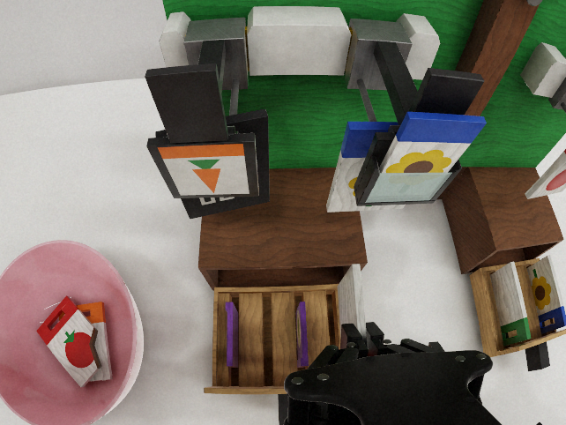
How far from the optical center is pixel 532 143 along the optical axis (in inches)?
9.77

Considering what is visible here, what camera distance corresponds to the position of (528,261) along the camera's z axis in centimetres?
27.5

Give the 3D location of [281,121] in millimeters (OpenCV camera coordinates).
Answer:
(-1, -62, 222)

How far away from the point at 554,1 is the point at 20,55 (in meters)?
0.62

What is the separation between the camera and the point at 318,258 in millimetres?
237

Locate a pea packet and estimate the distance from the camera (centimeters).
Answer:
(505,308), 24.6 centimeters

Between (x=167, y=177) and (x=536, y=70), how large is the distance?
232mm

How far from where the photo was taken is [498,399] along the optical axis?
238 mm

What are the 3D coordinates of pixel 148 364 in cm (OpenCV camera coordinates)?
(-11.4, 13.4, 25.3)

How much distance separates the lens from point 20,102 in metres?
0.41

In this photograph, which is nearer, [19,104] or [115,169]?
[115,169]

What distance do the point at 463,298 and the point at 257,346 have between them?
0.658 feet

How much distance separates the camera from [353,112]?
217mm

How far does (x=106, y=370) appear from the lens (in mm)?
230

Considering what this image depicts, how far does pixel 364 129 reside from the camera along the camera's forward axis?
0.13m

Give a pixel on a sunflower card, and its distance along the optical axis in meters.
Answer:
[420,154], 0.111 meters

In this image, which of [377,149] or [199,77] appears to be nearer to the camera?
[199,77]

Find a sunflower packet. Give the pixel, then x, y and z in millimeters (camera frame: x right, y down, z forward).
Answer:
(538,271), at (251, 61, 259)

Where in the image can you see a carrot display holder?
(195, 148)

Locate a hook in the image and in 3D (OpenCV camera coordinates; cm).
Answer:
(384, 70), at (4.5, -6.1, 13.2)

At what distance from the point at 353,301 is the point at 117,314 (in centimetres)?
20.4
